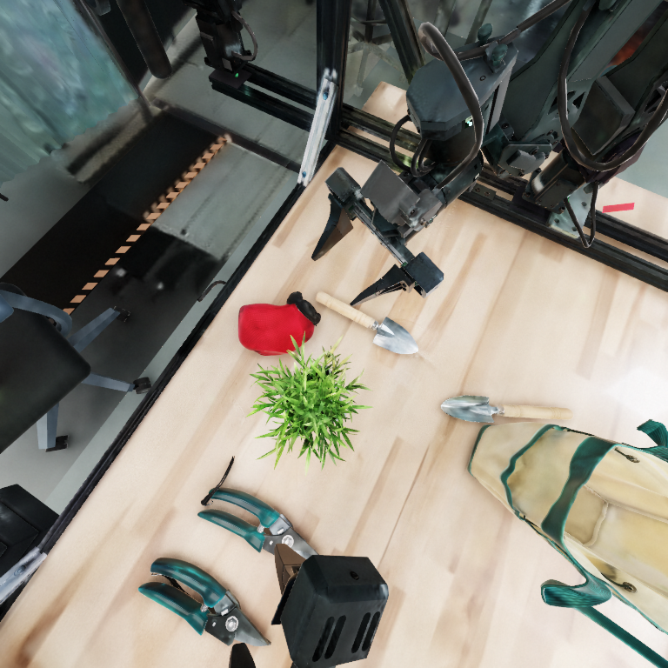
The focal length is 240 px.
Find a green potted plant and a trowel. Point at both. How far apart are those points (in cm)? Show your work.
Green potted plant: at (301, 405), depth ≈ 22.4 cm
Trowel: at (397, 337), depth ≈ 36.1 cm
Gap across the image ≈ 13.8 cm
Depth gap = 36.1 − 22.4 = 13.7 cm
Distance = √(gap across the image² + depth gap²) = √(13.8² + 13.7²) = 19.4 cm
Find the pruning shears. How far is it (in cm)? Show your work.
Location: (197, 612)
Opposite edges: (150, 566), (263, 646)
Size in pixels = √((263 − 150)² + (646 − 566)²) = 138 px
Physical size ≈ 15.7 cm
Depth = focal length × physical size ÷ size in pixels = 240 × 15.7 ÷ 138 = 27.3 cm
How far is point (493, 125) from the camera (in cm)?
22.3
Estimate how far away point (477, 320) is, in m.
0.38
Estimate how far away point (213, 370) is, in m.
0.35
